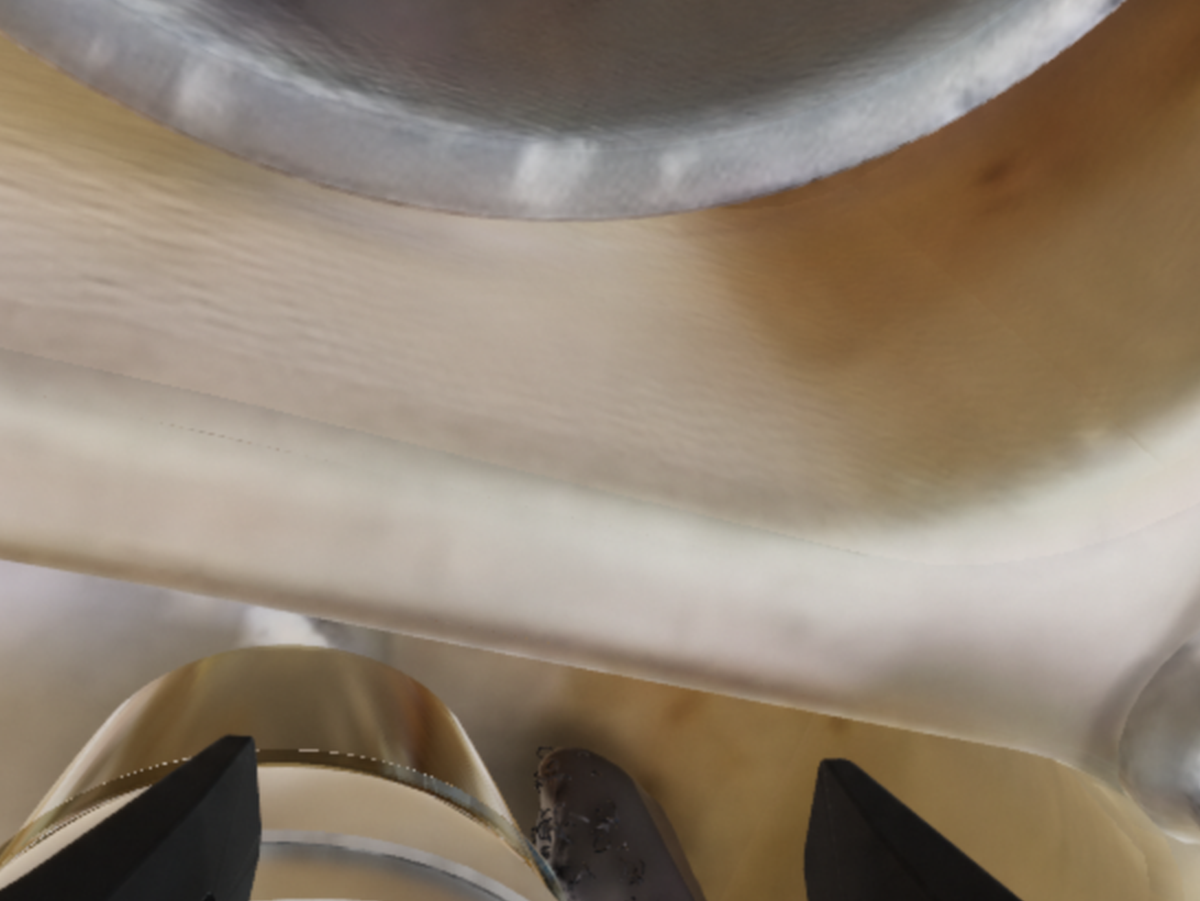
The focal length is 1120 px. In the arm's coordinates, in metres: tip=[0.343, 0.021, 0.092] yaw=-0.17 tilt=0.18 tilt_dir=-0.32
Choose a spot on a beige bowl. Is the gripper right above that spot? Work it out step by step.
Beige bowl: at (306, 811)
Going straight down, the gripper lands at: (496, 592)
Gap right in the image: about -0.029 m
Gap up in the image: about -0.079 m
Image right, in the arm's axes = (cos(yaw), sin(yaw)) = (cos(-0.17), sin(-0.17)) = (0.986, -0.169)
Image up, in the arm's axes = (-sin(yaw), cos(yaw)) = (0.169, 0.986)
Move = gap right * image right + gap up * image up = -0.029 * (0.986, -0.169) + (-0.079) * (0.169, 0.986) = (-0.042, -0.073) m
Target = tip + move = (0.343, 0.021) + (-0.042, -0.073) = (0.301, -0.052) m
Length of the move = sqrt((-0.042)^2 + (-0.073)^2) = 0.084 m
Lined up (within 0.02 m)? 0.084 >= 0.02, so no
